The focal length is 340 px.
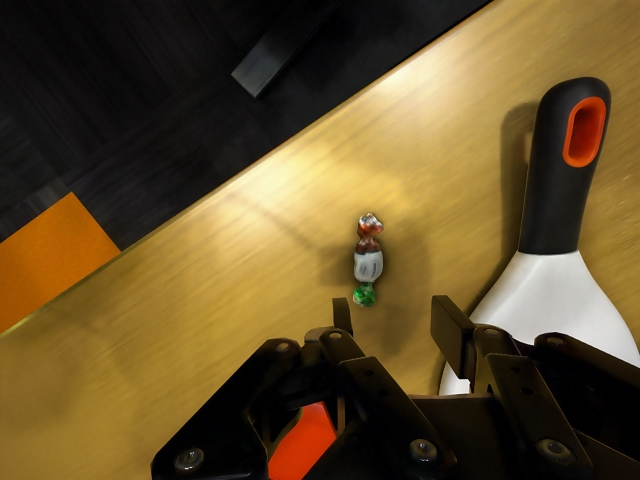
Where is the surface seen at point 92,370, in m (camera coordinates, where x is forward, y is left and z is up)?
(0.261, 0.175, -0.100)

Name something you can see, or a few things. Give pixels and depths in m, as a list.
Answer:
- wrapped candy (365,270): 0.228 m

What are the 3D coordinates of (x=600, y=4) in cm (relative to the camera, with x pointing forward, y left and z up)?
(20.9, -17.3, 14.5)

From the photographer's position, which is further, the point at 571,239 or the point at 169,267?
the point at 169,267

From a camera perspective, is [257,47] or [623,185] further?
[257,47]

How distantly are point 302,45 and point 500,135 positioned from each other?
28.32 inches

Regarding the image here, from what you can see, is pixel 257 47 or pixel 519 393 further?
pixel 257 47

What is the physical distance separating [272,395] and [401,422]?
5.7 centimetres

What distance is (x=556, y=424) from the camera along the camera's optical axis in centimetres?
7.2

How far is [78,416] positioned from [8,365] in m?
0.065

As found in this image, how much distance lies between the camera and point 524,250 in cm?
22.2

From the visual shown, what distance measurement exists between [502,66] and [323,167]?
0.428 feet

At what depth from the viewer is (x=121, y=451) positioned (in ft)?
0.908

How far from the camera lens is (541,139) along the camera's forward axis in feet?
0.644

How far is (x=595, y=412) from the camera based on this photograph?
0.353 ft

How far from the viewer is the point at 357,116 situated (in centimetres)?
22.2

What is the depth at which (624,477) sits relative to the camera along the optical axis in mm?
68

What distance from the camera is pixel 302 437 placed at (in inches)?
10.49
